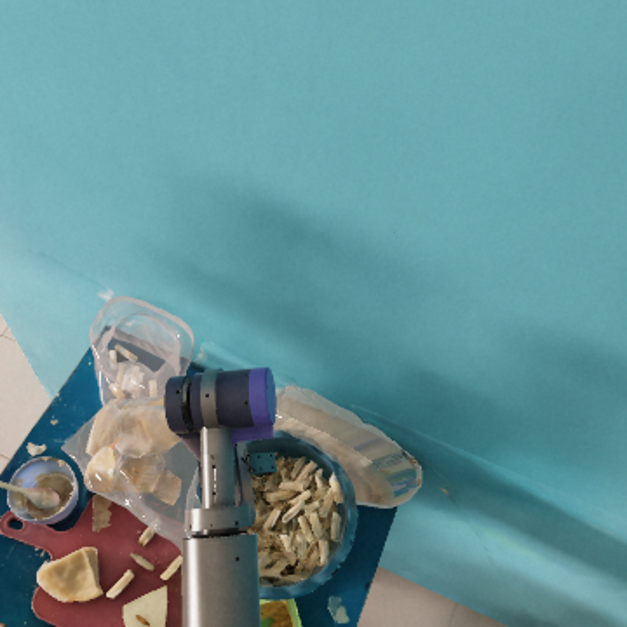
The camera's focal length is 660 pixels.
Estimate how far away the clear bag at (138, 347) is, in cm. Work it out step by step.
Actual size ≈ 15.7 cm
Edges: (92, 354), (194, 340)
Size in the image = √((194 − 92)² + (354 − 340)²) = 103 px
Depth = focal length × actual size / size in the image = 660 × 15.7 / 103 = 100.6 cm
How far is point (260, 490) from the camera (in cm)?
102.8
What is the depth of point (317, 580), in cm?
91.9
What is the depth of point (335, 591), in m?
1.008
